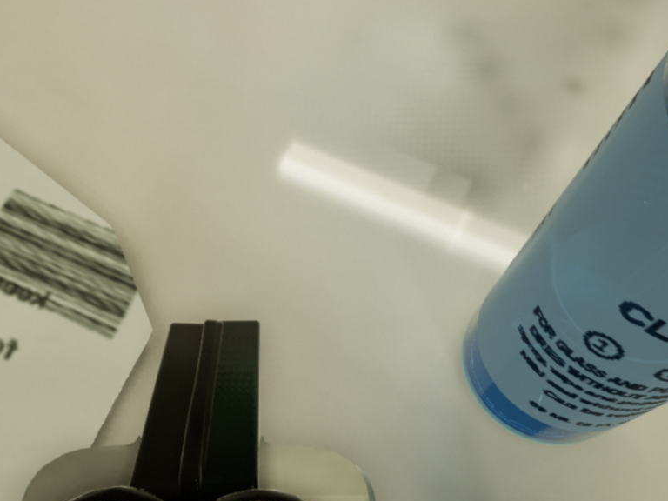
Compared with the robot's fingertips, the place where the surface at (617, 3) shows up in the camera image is higher.
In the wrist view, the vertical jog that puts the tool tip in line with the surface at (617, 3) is 4.9 cm up.
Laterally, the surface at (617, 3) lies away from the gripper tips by 9.4 cm right.
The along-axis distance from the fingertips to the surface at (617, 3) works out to 9.6 cm.
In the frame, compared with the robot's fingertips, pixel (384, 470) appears lower.
